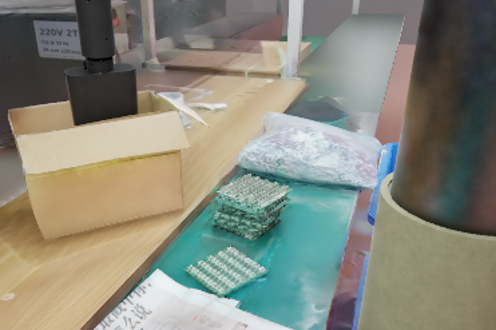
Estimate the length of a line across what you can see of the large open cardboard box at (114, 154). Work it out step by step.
Real span ≈ 23.1 cm
Edge pixels: (24, 176), (186, 137)
Span in the image = √((186 − 24)² + (176 − 137)²) = 167 px
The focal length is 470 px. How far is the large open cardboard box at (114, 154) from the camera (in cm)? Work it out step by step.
Distance = focal length × real span / span in the image = 470 × 23.1 / 167 = 65.0 cm
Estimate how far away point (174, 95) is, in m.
1.262
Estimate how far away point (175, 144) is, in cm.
67.1
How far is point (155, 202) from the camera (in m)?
0.753
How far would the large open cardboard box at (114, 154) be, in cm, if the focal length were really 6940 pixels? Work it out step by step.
Distance = focal length × real span / span in the image = 6940 × 23.1 / 167 = 960.0 cm
